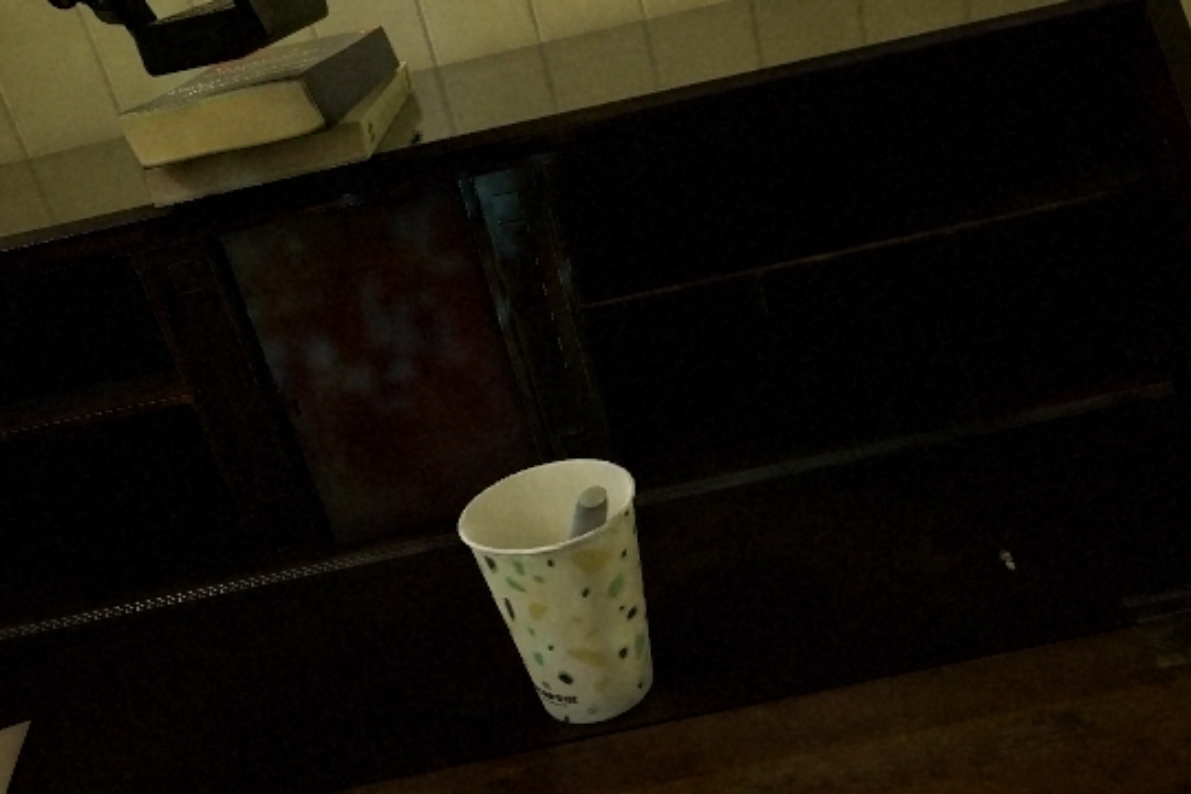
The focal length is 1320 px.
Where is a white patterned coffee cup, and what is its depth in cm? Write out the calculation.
Location: (583, 671)
Opposite edges: (527, 470), (641, 697)
Size in pixels = sqrt((641 - 527)^2 + (697 - 470)^2) = 254 px
Physical size: about 13.0 cm
Depth = focal length * physical size / size in pixels = 1320 * 13.0 / 254 = 67.6 cm
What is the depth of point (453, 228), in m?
0.806
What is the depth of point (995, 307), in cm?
100.8
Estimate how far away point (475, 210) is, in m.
0.789
